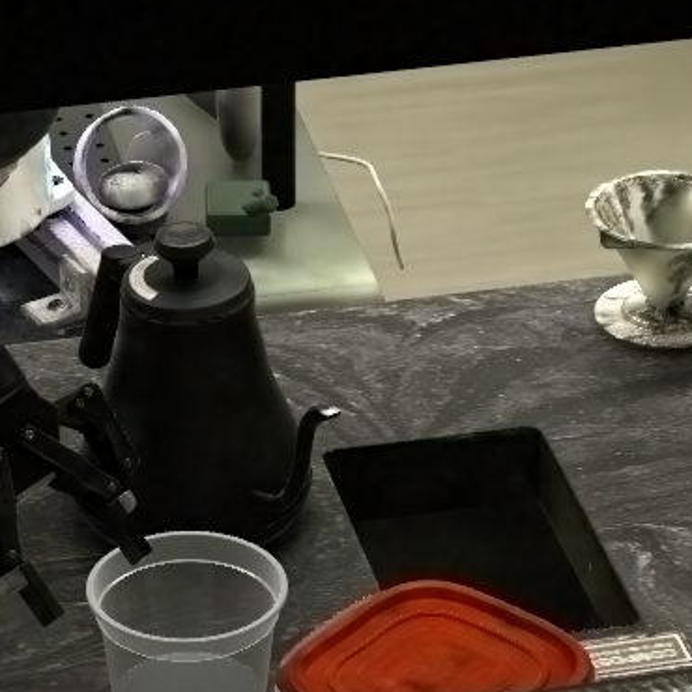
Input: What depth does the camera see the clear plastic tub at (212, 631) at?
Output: About 2.56 m.
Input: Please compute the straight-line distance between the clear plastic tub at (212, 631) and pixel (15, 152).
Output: Roughly 0.33 m in a straight line.
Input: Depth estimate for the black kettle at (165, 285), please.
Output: About 2.61 m from the camera.
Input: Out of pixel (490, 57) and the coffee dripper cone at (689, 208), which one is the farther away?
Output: The coffee dripper cone at (689, 208) is farther.
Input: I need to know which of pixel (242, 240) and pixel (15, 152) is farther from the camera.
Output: That would be pixel (242, 240).
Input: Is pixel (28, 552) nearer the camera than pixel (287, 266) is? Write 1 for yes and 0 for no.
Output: 1
